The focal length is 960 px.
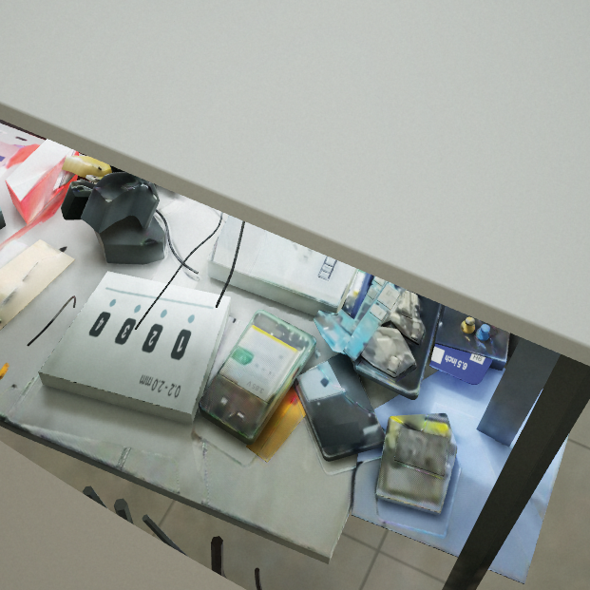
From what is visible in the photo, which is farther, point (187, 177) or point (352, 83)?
point (352, 83)

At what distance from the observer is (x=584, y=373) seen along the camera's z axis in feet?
1.99

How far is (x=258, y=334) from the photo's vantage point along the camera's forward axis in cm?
116.1

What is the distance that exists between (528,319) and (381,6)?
27.0 cm

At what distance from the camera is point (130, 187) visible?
45.89 inches

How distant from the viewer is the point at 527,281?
0.55 metres

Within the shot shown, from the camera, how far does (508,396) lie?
1036 millimetres

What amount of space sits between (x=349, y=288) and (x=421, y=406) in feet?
0.59

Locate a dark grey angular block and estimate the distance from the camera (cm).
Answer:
[127,237], 120.9 cm

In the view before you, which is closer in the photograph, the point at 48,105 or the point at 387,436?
the point at 48,105

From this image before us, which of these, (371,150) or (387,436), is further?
(387,436)

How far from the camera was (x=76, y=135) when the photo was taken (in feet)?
1.96

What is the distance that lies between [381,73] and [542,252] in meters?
0.17

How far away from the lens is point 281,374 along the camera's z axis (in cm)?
113.2

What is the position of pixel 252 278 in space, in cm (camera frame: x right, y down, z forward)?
(-5.3, -2.0, 119.0)

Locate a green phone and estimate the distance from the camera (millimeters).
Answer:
(261, 422), 1098 millimeters

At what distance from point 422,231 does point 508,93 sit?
13.5cm

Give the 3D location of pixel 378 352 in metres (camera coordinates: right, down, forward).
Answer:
(0.099, 0.068, 1.135)

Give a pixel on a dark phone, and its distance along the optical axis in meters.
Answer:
(344, 413), 1.118 meters

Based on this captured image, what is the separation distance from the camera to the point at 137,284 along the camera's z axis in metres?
1.18

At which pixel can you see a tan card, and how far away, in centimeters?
(19,286), 120.1 centimeters
